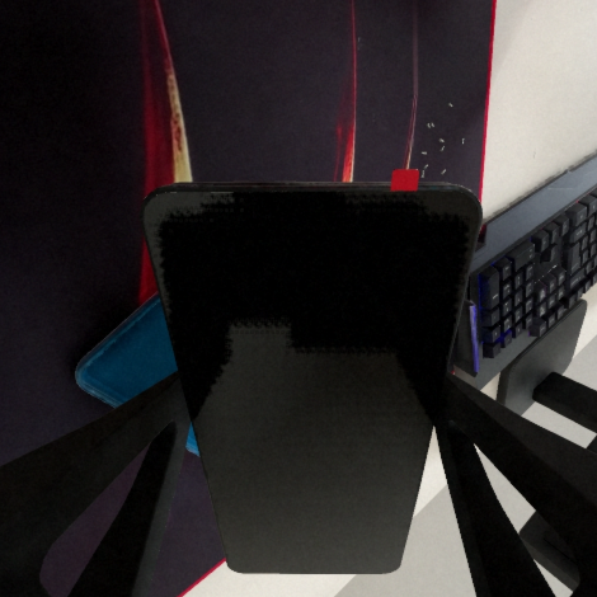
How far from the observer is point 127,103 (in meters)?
0.152

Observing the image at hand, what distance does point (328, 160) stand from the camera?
0.700ft

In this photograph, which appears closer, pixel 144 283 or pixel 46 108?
pixel 46 108

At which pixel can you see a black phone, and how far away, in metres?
(250, 313), 0.093 metres

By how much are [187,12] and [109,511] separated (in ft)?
0.809

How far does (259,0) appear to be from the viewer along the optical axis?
16.6 cm

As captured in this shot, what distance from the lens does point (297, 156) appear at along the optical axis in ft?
0.662

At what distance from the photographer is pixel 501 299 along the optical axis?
0.339m

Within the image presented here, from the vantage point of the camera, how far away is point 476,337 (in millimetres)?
346

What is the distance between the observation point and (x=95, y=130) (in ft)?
0.490

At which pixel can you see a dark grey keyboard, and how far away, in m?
(497, 320), 0.342 m

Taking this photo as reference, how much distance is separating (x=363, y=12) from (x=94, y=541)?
32.0cm

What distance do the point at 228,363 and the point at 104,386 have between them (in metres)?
0.112

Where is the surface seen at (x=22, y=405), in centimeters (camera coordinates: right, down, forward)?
(-12.0, 4.7, 16.7)

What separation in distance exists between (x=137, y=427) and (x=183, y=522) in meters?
0.207

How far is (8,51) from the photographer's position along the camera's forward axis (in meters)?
0.129

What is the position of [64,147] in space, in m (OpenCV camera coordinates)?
(-0.087, -0.056, 0.146)

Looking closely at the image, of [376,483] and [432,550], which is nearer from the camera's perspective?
[376,483]
